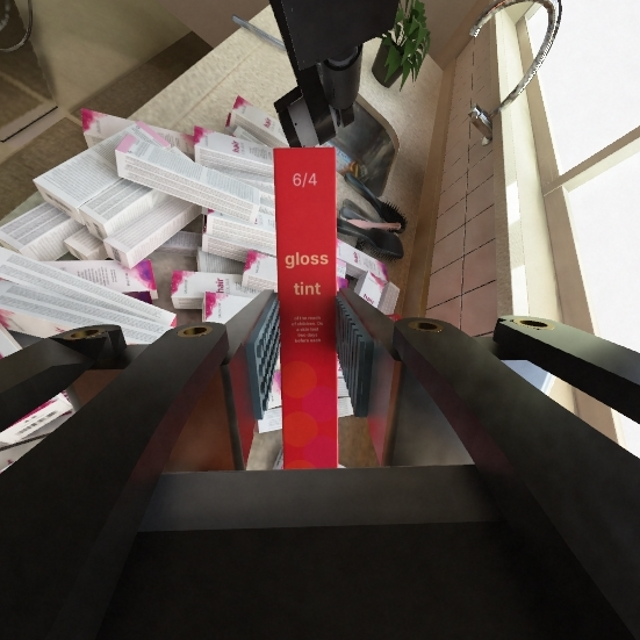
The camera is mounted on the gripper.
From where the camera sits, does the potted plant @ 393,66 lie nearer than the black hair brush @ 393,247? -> no
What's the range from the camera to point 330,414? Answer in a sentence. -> The camera sees point 330,414 at a depth of 10.4 centimetres.
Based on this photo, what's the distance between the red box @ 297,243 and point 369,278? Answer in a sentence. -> Measured in 3D, the distance from the red box @ 297,243 to point 369,278 is 42.1 centimetres.
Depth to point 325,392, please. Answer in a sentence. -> The z-distance from the camera to point 325,392 is 10.4 centimetres.
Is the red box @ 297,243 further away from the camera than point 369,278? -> no
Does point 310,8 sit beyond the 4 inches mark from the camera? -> yes
